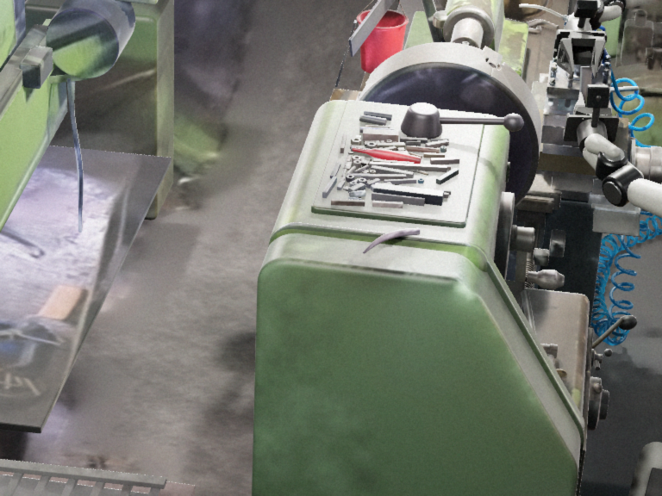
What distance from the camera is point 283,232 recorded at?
336.2cm

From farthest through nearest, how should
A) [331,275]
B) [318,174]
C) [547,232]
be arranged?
[547,232], [318,174], [331,275]

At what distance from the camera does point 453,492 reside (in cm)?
345.6

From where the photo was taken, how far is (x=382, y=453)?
3438mm

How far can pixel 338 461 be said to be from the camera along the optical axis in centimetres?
346.3

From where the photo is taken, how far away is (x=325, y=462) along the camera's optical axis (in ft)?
11.38

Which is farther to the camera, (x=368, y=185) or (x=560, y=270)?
(x=560, y=270)

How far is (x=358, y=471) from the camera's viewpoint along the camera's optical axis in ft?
11.37

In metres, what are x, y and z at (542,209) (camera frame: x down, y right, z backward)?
(-0.084, 0.463, -4.206)

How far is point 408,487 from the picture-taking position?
3.47 m

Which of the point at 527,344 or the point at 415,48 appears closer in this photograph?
the point at 527,344

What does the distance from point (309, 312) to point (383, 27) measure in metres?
1.34

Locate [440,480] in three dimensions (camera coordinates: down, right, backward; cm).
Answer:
(41.9, 19.6, -344.9)

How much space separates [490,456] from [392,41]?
1.41 m

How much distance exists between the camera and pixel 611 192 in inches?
142.68

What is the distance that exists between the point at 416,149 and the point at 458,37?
853 millimetres

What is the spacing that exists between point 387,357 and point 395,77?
777 mm

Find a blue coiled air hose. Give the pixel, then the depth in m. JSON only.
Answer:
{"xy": [617, 249], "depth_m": 5.553}

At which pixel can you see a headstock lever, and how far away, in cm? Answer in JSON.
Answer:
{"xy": [417, 118], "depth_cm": 363.3}

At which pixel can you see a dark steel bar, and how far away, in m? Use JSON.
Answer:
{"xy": [435, 196], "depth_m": 3.414}
